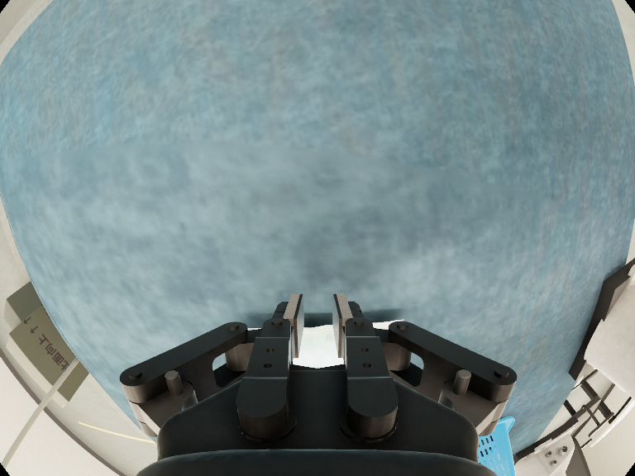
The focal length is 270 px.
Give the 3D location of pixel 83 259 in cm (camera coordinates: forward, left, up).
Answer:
(16.1, 19.2, -1.7)

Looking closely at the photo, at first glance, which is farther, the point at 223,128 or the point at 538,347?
the point at 538,347

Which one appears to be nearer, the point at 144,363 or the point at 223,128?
the point at 144,363

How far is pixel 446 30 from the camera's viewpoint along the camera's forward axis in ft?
0.38

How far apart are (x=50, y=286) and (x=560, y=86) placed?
49.0 centimetres

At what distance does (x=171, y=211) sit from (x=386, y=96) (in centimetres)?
14.6

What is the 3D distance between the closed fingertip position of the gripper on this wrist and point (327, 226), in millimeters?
51

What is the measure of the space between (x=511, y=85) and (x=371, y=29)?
0.330 ft

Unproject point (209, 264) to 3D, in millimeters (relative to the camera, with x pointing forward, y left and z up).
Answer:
(165, 70, -18)

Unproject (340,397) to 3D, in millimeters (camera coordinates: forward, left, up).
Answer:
(66, -6, -45)

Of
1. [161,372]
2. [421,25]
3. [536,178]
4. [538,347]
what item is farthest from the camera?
[538,347]

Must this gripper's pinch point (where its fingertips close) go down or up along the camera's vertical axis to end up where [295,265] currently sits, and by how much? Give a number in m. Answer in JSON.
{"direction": "up", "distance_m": 0.026}

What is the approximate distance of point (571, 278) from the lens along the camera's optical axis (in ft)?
0.59

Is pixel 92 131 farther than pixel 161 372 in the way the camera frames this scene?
Yes

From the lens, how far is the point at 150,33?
0.360ft

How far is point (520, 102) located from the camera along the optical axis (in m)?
0.13

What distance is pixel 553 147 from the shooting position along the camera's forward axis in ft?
0.46

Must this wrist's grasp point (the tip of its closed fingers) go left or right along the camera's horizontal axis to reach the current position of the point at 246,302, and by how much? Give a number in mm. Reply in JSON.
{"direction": "left", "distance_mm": 49}

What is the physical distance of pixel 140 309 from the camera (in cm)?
17.8

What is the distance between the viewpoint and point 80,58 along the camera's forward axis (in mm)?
107

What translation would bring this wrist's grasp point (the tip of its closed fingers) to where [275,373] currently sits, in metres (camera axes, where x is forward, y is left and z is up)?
(-0.081, 0.012, 0.005)

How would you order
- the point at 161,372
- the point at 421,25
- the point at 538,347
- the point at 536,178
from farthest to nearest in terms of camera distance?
the point at 538,347 > the point at 536,178 > the point at 421,25 > the point at 161,372

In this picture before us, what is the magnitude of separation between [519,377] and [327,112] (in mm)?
349

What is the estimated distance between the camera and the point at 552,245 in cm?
16.7

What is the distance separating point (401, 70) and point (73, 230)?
262 mm

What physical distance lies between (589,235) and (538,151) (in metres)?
0.12

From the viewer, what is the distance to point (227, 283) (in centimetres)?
17.0
